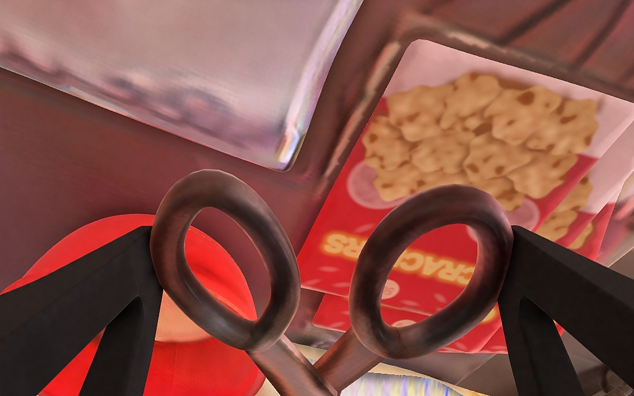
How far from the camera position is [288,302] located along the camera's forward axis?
119mm

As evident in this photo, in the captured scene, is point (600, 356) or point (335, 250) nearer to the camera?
point (600, 356)

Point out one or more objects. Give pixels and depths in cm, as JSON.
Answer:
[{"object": "scissors", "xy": [383, 340], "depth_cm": 12.7}]

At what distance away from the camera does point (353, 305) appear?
0.391ft

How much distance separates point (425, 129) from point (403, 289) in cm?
8.6

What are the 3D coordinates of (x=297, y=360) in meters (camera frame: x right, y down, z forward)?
(-0.005, 0.038, 0.134)

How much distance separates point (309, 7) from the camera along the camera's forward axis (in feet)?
0.54

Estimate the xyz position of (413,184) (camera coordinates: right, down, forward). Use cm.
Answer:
(3.6, -0.5, 21.4)

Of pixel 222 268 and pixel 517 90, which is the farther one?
pixel 222 268

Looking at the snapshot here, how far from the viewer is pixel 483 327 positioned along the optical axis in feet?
0.91

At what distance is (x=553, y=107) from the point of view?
191mm

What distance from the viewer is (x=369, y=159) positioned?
206 mm

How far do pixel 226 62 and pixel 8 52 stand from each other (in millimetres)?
67

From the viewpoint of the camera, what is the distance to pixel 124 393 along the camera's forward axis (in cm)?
9.7

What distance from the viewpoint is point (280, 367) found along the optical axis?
0.447ft

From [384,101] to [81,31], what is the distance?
0.314 ft
